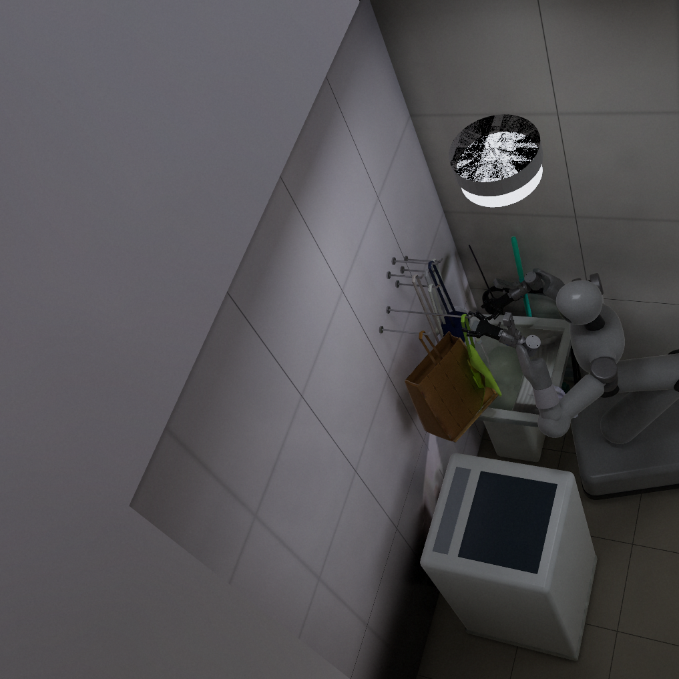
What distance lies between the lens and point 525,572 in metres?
3.495

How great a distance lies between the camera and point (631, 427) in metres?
4.231

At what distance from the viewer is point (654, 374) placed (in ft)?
12.885

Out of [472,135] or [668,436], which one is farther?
[668,436]

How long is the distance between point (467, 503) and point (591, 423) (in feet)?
3.671

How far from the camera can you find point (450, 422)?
3777mm

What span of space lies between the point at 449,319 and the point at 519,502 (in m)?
0.817

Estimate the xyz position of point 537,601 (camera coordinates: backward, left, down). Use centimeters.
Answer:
(-355.3, -79.4, 105.0)

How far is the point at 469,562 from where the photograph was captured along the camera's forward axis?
3.590m

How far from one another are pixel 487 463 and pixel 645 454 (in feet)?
3.343

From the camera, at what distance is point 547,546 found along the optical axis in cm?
352.3

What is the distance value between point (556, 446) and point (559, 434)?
1382 mm

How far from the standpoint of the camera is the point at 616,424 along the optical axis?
4273 millimetres

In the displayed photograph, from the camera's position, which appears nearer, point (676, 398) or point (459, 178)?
point (459, 178)

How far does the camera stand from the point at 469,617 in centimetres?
413.4

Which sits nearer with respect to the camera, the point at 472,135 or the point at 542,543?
the point at 472,135

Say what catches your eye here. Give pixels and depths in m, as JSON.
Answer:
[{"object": "washing machine", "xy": [500, 549], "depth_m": 3.577}, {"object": "brown bag", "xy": [448, 396], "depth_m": 3.742}, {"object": "green cloth", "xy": [475, 362], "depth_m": 3.737}]

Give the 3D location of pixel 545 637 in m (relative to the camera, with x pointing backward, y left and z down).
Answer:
(-3.997, -0.929, 1.340)
